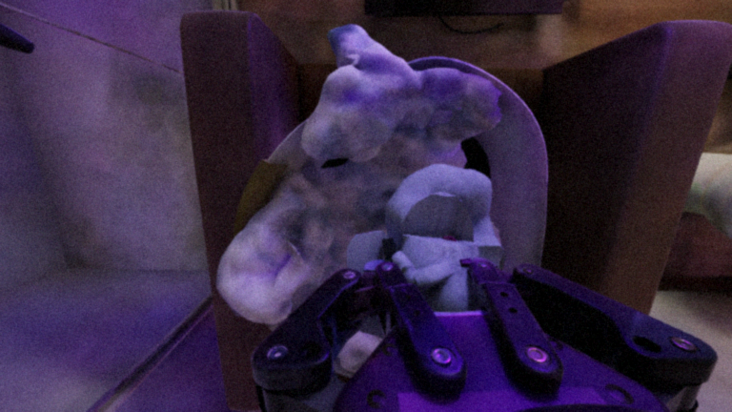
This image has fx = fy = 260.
[INFO] the spot at (493, 51) depth from viewpoint (centimeters): 97.2
[INFO] the spot at (337, 406) / the spot at (369, 133) distance (centimeters): 23.3
[INFO] farther of the spot at (337, 406) and the spot at (530, 231): spot at (530, 231)
[INFO] the spot at (530, 231) ↔ the spot at (493, 51) distance (centimeters): 94.4
[INFO] measured distance the spot at (286, 86) to the spot at (368, 1) (centimeters): 60.2
[INFO] camera-to-spot at (286, 86) distance (centimeters): 49.8
